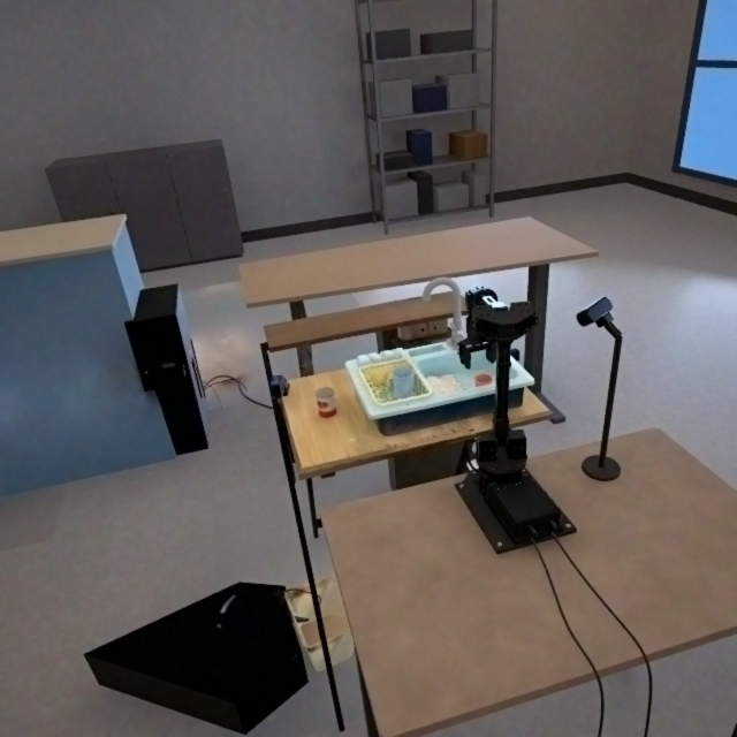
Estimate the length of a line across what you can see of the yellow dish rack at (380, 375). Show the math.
Physical size ≈ 13.4 cm
Edges: (366, 387), (422, 376)
Apparent size = √((422 - 366)² + (387 - 376)²) = 57 px
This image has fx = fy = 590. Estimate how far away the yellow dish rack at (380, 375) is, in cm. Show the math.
Depth = focal length × physical size / apparent size = 590 × 13.4 / 57 = 138.7 cm
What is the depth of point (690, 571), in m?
0.98
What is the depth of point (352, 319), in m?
1.71
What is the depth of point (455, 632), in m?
0.92
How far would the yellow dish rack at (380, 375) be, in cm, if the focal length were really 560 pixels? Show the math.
Depth = focal length × physical size / apparent size = 560 × 13.4 / 57 = 131.6 cm
